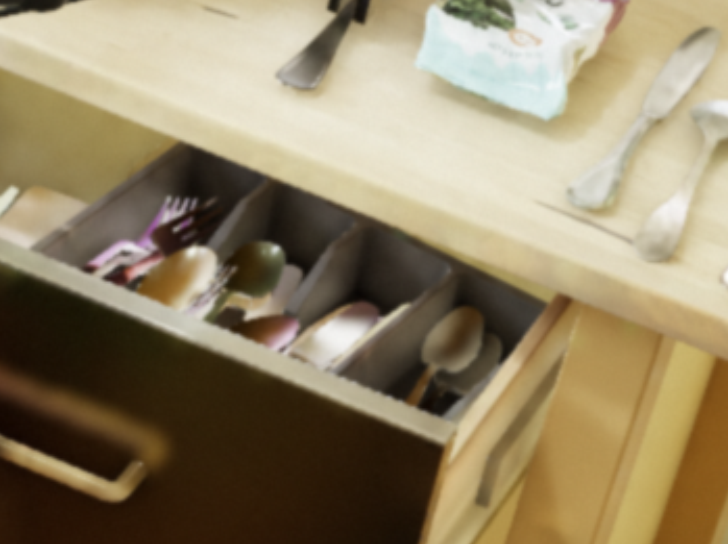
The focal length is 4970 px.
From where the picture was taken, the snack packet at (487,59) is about 2.75 meters away.
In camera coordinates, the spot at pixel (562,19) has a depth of 2.78 meters.
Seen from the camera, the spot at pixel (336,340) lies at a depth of 2.87 meters.
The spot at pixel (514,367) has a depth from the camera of 2.72 meters.
